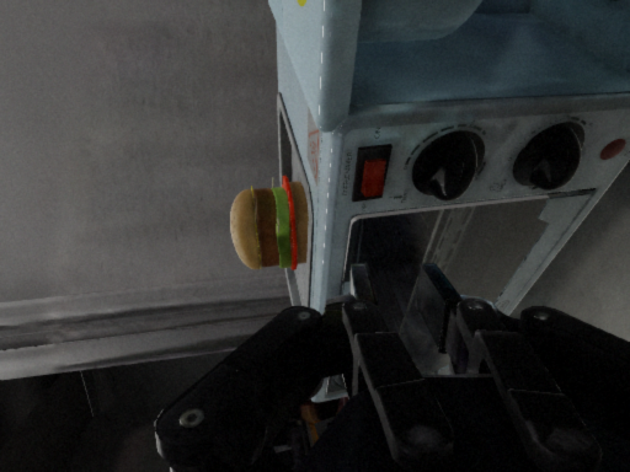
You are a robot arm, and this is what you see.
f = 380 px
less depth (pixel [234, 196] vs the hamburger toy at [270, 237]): hamburger toy at [270, 237]
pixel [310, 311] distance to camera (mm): 122
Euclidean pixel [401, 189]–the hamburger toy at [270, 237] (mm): 130
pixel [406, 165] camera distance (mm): 180
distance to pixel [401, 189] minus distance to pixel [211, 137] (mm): -912
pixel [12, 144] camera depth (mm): 1015
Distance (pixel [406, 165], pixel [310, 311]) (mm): 94
